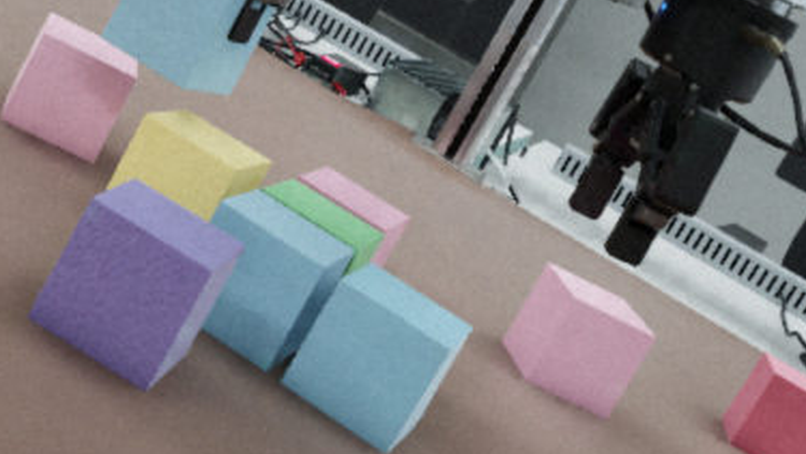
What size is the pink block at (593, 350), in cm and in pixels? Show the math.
Real size ≈ 8.1 cm
Opposite edges: (522, 309), (633, 374)
Size in pixels = √((633 − 522)² + (374 − 309)²) = 129 px
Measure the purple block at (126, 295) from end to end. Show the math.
Real size ≈ 7.9 cm
Opposite edges: (90, 357), (180, 206)
Size in pixels = √((180 − 90)² + (357 − 206)²) = 176 px
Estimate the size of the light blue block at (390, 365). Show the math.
Real size ≈ 7.0 cm
Opposite edges: (316, 318), (434, 393)
Size in pixels = √((434 − 316)² + (393 − 318)²) = 140 px
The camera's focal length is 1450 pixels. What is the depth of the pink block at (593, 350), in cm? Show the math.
Depth = focal length × real size ÷ size in pixels = 1450 × 8.1 ÷ 129 = 91.0 cm
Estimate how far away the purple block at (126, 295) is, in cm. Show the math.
Depth = focal length × real size ÷ size in pixels = 1450 × 7.9 ÷ 176 = 65.1 cm
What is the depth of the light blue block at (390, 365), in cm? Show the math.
Depth = focal length × real size ÷ size in pixels = 1450 × 7.0 ÷ 140 = 72.5 cm
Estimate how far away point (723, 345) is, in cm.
132.1
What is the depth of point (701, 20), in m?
0.84
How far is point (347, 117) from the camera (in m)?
1.44
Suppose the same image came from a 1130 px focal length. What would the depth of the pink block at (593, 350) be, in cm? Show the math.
Depth = focal length × real size ÷ size in pixels = 1130 × 8.1 ÷ 129 = 71.0 cm
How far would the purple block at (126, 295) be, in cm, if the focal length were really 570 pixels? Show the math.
Depth = focal length × real size ÷ size in pixels = 570 × 7.9 ÷ 176 = 25.6 cm
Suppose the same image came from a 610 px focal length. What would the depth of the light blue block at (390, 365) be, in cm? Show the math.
Depth = focal length × real size ÷ size in pixels = 610 × 7.0 ÷ 140 = 30.5 cm
